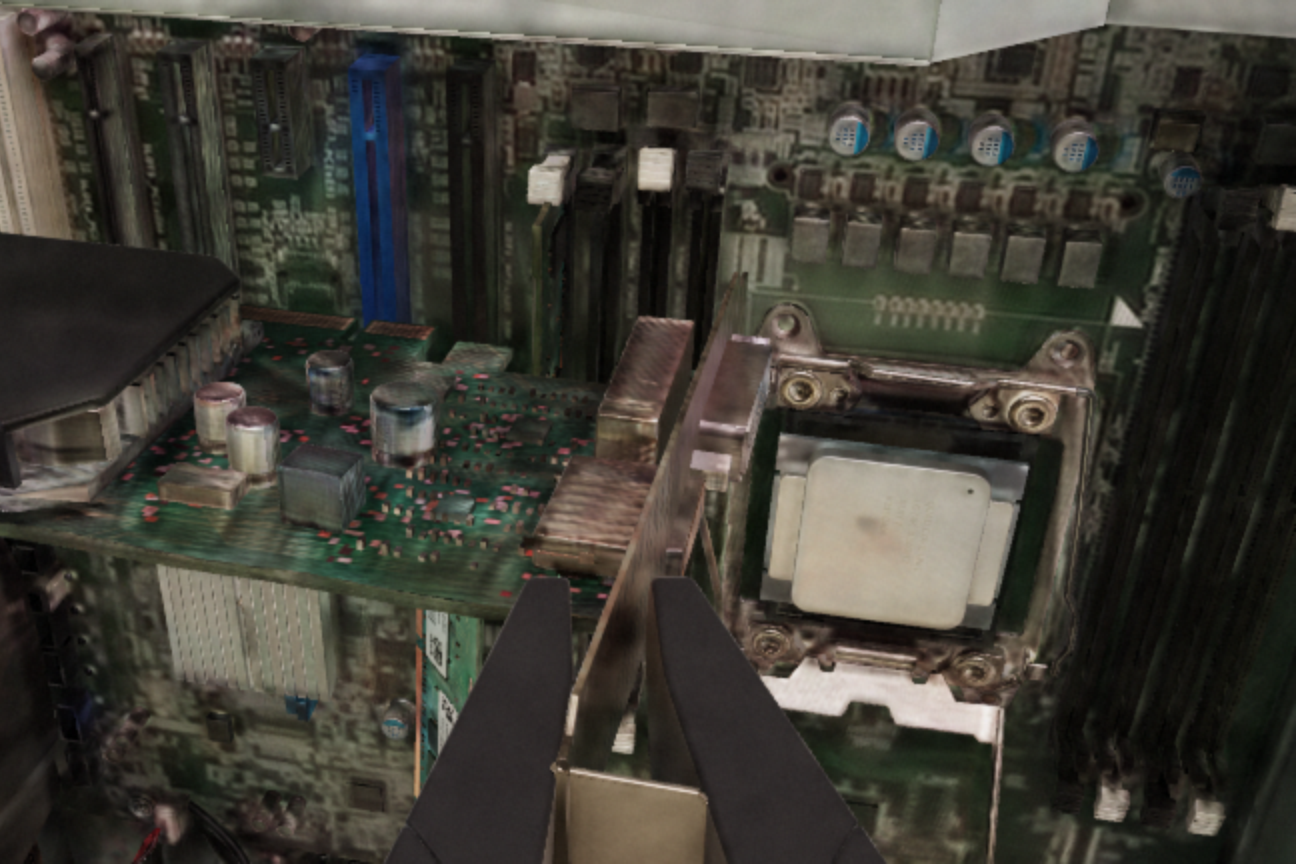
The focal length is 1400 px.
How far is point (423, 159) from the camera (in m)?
0.295
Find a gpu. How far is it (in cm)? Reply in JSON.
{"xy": [475, 493], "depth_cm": 17.2}
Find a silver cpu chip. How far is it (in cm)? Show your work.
Pixel: (843, 539)
Edge pixels: (770, 519), (1009, 549)
Apparent size = √((1009 - 770)² + (549 - 519)²) = 241 px
True size ≈ 5.1 cm
Distance from the camera = focal length · true size / apparent size = 1400 · 5.1 / 241 = 29.6 cm
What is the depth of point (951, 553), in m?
0.304
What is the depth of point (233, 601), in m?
0.357
